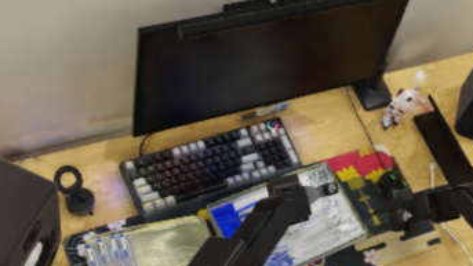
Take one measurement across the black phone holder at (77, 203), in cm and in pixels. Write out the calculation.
Actual size ≈ 11.2 cm
Opposite edges: (63, 165), (85, 214)
Size in pixels = √((85 - 63)² + (214 - 165)²) = 54 px
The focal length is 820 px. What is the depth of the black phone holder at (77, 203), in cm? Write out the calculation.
Depth = focal length · actual size / size in pixels = 820 · 11.2 / 54 = 170.1 cm
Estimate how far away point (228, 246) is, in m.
1.428
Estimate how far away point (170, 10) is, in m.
1.606
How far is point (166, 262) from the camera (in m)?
1.717
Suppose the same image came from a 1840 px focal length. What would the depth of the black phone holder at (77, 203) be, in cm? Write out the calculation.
Depth = focal length · actual size / size in pixels = 1840 · 11.2 / 54 = 381.6 cm
